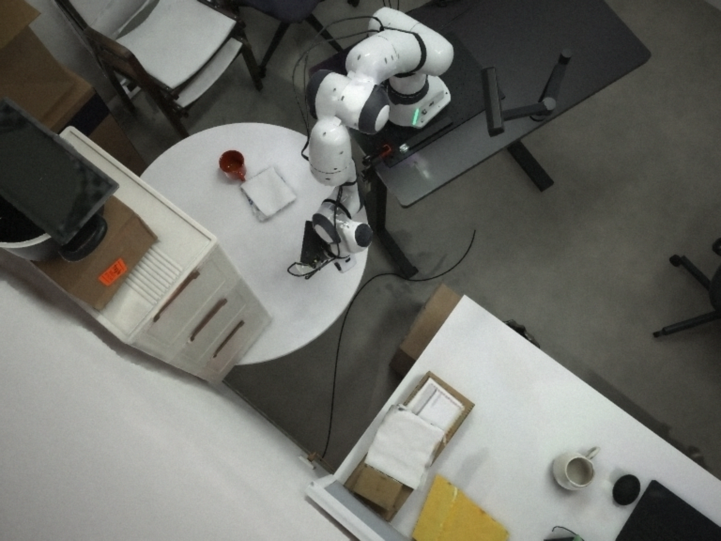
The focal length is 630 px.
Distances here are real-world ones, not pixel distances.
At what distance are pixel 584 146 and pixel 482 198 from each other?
594 millimetres

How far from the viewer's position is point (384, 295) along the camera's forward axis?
2950 millimetres

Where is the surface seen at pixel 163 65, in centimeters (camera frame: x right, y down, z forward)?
(-83.5, -87.1, 266.6)

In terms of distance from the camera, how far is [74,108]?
240.2 centimetres

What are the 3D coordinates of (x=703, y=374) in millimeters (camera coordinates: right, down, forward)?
(1540, 466, 2820)

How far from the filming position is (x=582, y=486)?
6.246 ft

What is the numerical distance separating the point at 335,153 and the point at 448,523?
3.918 feet

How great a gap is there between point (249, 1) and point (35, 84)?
41.44 inches

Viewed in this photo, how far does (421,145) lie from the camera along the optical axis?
2.04m

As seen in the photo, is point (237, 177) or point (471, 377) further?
point (237, 177)

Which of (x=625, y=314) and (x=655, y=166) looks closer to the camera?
(x=625, y=314)

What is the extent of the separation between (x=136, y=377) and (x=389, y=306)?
1.76 metres

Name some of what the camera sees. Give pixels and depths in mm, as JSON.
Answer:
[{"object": "chair", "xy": [171, 60], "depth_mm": 2681}, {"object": "cardboard box", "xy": [435, 409], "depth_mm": 1989}, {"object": "white folded cloth", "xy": [264, 197], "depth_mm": 2270}]

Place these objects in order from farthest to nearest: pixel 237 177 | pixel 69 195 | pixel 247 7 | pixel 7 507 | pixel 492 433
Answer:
pixel 247 7
pixel 237 177
pixel 492 433
pixel 69 195
pixel 7 507

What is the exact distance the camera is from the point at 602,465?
201.3 cm

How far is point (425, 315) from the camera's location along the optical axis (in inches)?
96.10

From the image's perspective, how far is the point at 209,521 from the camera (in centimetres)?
76.1

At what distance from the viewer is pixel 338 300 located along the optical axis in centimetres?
218.3
